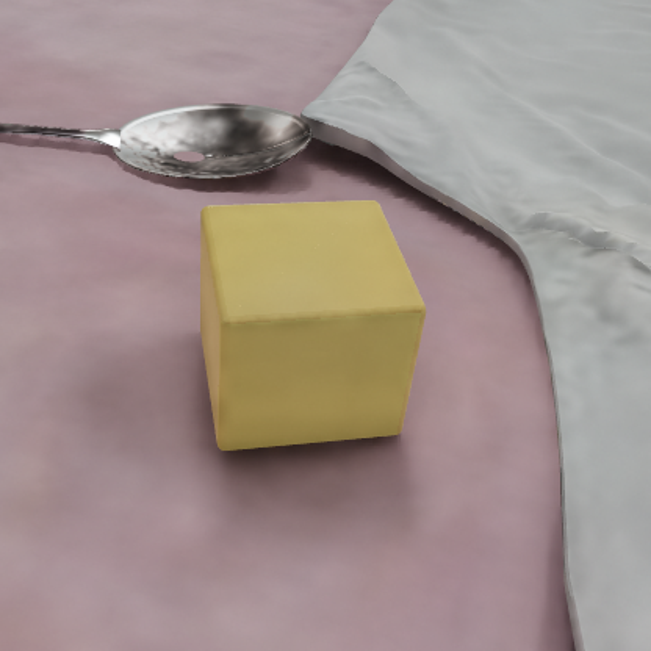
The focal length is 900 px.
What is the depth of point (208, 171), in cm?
24.2
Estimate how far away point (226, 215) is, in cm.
17.1
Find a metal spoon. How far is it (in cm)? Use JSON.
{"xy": [235, 149], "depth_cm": 25.2}
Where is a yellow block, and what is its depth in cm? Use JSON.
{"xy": [348, 324], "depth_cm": 15.2}
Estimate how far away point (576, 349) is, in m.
0.195
